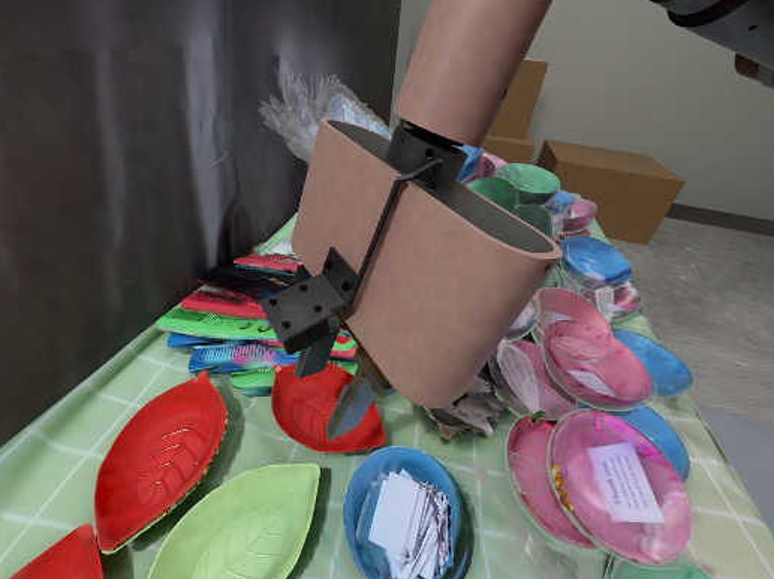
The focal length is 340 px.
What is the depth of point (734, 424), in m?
0.68
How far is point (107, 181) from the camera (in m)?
0.28
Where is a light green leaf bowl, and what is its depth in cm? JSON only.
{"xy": [223, 549], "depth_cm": 21.9}
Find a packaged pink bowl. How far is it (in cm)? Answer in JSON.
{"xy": [613, 461], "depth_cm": 22.3}
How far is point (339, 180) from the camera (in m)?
0.17
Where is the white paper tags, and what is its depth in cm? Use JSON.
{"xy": [409, 546], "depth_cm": 20.6}
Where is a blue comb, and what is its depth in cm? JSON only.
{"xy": [184, 343], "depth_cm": 33.8}
